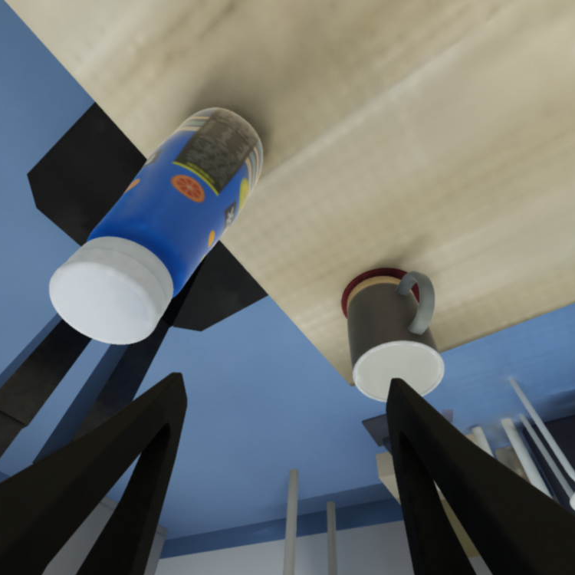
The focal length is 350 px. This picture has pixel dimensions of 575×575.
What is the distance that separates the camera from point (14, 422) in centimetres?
36.6

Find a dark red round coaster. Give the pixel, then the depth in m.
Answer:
(353,284), 0.376 m

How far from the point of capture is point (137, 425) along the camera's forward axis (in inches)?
3.17

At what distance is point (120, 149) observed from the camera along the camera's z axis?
0.78 m

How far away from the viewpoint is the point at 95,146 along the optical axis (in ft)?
2.57

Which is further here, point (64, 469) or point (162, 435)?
point (162, 435)

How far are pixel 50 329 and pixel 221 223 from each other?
383 millimetres

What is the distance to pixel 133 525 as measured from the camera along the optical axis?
0.282 feet

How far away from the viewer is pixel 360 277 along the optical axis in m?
0.37

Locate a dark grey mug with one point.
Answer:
(397, 328)

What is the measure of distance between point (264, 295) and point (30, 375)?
65.2 cm

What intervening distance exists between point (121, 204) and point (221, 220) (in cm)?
5.7

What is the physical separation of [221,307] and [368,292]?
74.9 centimetres

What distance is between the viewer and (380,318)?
31.0cm

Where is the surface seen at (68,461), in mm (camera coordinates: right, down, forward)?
(-41, 32, 65)

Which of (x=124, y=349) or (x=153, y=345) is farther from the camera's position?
(x=153, y=345)

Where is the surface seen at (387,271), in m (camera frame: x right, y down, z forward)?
(0.106, -0.017, 0.363)

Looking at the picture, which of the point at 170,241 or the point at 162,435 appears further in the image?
the point at 170,241

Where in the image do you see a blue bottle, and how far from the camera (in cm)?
(218, 142), 21.8 cm

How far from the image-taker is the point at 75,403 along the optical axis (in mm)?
482
